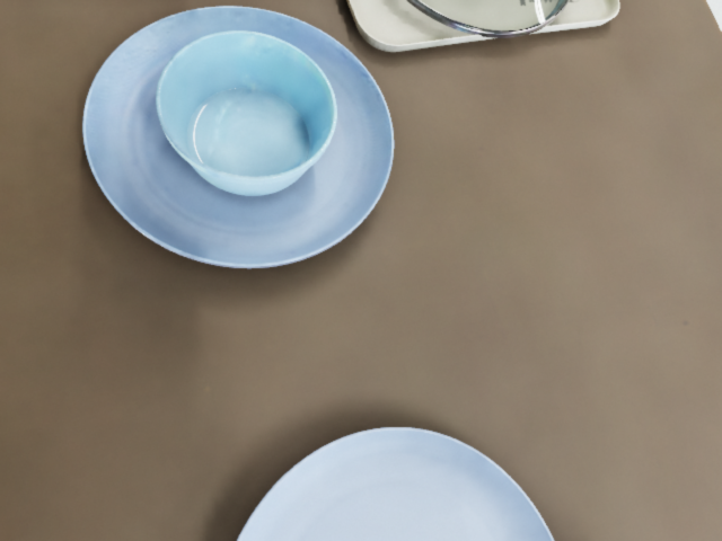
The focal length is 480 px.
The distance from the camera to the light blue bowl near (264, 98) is 15.1 inches.
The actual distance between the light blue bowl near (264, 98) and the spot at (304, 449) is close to 10.6 inches.
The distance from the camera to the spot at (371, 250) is 14.9 inches.
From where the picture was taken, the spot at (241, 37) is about 13.6 inches away.
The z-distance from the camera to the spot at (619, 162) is 18.3 inches.
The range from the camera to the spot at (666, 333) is 16.4 inches.
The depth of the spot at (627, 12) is 21.1 inches.
